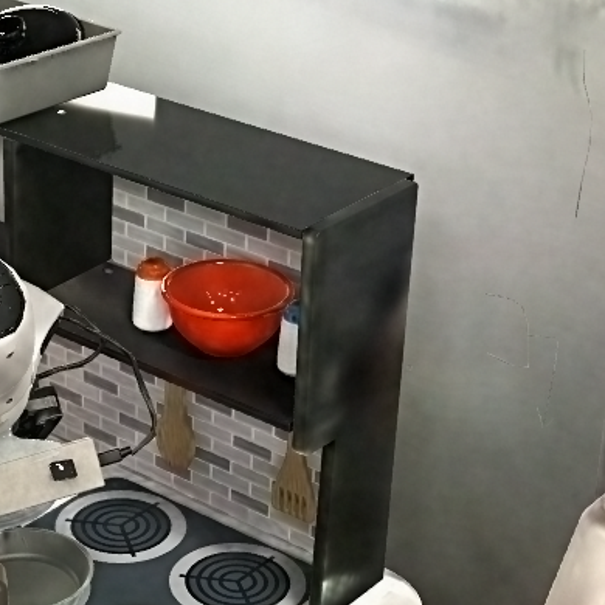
**Question:** Estimate the distance between the camera and the red bowl at (236, 320).
**Answer:** 4.6 ft

**Question:** Find which of the wooden slotted spatula at (297, 487) and the point at (560, 576) lies farther from the camera.
**Answer:** the wooden slotted spatula at (297, 487)

**Question:** What depth would a depth sensor at the camera report for the point at (248, 328)?
**Answer:** 4.7 ft

